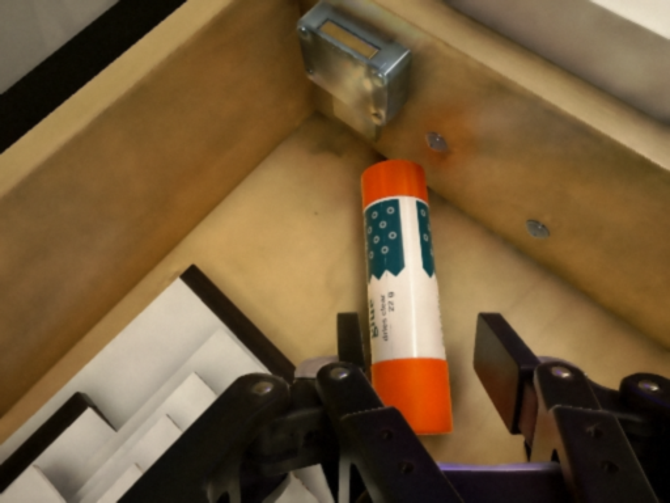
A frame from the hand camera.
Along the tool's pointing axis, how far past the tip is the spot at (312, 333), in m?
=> 0.028 meters.
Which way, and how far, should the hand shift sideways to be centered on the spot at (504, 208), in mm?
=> Right 39 millimeters.
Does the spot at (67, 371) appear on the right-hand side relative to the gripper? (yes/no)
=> No.
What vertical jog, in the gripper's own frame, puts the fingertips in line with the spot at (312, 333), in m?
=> Down 0.013 meters.
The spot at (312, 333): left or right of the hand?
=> Left.
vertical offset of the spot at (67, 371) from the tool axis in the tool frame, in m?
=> Down 0.029 meters.
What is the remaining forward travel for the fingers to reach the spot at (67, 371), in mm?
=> 27 millimeters.
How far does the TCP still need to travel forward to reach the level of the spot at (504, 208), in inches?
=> 1.3 inches.
